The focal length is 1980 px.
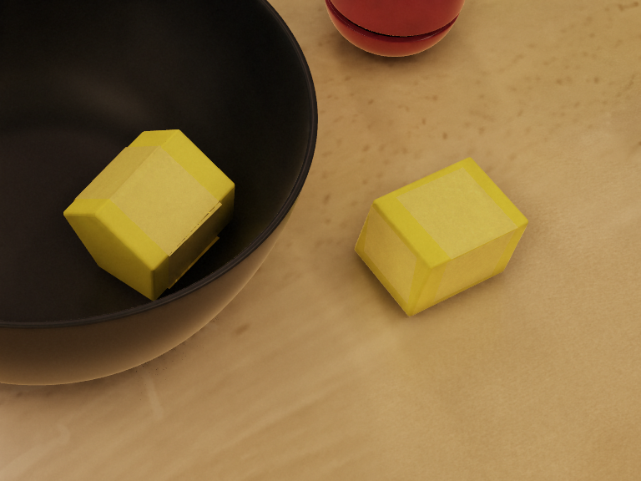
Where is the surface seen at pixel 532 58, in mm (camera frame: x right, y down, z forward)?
(78, -67, 726)

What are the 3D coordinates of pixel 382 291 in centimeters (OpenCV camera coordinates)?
(2.0, 1.7, 65.3)

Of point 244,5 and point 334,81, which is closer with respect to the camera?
point 244,5

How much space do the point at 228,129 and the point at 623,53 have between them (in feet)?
0.533

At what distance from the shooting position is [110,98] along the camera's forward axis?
682 millimetres

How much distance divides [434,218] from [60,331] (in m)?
0.137

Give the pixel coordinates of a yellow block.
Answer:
(164,217)

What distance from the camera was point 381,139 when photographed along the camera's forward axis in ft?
2.279

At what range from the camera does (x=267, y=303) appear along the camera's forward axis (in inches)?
25.40

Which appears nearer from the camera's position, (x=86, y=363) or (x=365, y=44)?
(x=86, y=363)

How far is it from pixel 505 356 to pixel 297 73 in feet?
0.372

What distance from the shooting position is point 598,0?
74.9 centimetres

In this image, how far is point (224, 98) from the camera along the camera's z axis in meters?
0.663

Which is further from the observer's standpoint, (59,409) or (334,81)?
(334,81)

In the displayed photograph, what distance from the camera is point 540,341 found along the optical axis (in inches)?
25.39

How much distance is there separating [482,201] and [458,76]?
9.3 centimetres

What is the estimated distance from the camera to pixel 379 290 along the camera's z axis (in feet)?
2.141

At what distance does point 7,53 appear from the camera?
67.8 cm
